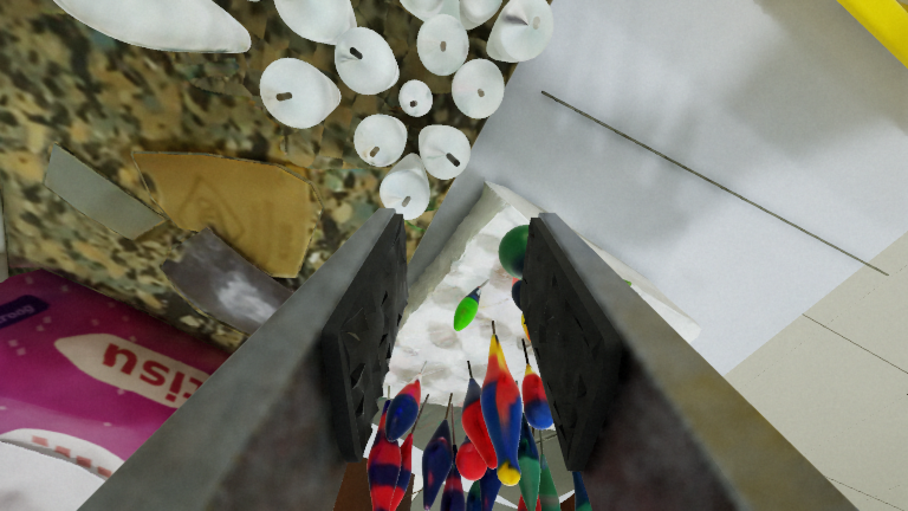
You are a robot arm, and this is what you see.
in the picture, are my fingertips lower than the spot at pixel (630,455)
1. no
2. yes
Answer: 1. no
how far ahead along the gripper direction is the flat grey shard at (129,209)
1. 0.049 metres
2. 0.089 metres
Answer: 2. 0.089 metres
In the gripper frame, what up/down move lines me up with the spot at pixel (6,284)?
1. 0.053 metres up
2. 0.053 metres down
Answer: 2. 0.053 metres down
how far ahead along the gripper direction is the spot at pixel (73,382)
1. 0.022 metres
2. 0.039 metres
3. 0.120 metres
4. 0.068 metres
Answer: 2. 0.039 metres
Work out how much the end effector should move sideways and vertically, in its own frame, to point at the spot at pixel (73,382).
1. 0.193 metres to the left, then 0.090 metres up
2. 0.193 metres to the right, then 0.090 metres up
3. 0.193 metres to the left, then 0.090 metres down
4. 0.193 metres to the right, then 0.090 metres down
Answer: 3. 0.193 metres to the left, then 0.090 metres down
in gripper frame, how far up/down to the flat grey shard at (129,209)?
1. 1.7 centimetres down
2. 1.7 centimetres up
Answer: 1. 1.7 centimetres down
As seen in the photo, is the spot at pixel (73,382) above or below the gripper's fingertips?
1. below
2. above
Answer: 1. below
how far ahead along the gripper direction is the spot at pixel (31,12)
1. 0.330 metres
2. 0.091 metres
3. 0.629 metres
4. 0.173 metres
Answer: 2. 0.091 metres
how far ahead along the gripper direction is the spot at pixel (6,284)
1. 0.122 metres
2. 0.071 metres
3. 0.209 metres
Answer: 2. 0.071 metres
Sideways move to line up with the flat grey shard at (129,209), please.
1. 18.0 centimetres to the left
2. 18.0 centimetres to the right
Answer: 1. 18.0 centimetres to the left
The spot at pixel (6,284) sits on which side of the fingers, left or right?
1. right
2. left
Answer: 2. left
